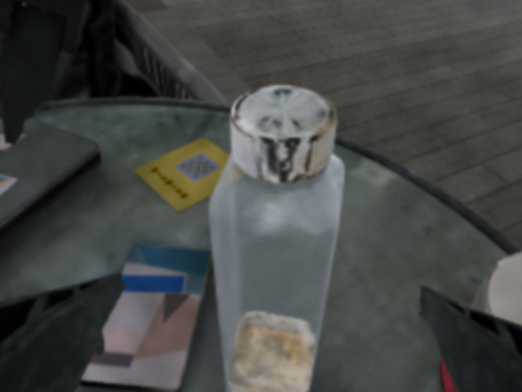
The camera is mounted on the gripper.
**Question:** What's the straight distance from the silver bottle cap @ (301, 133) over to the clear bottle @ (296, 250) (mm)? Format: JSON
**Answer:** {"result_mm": 44}

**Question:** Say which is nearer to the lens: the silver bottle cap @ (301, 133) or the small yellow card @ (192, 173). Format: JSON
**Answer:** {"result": "silver bottle cap"}

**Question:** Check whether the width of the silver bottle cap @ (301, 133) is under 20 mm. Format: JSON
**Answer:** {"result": false}

